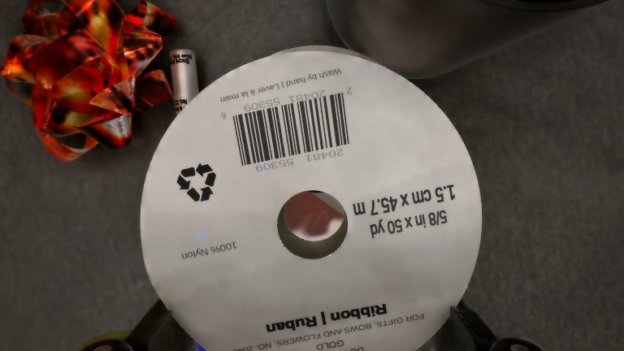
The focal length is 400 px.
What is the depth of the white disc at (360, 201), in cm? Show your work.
True size ≈ 9.8 cm
Edge pixels: (141, 201), (480, 201)
Apparent size = 480 - 141 = 339 px
Depth = focal length × true size / apparent size = 400 × 9.8 / 339 = 11.6 cm
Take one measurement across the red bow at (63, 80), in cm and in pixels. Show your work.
True size ≈ 7.0 cm
Edge pixels: (4, 80), (167, 80)
Apparent size = 167 - 4 = 163 px
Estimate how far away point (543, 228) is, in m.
0.195
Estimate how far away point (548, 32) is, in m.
0.189
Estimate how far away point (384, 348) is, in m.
0.119
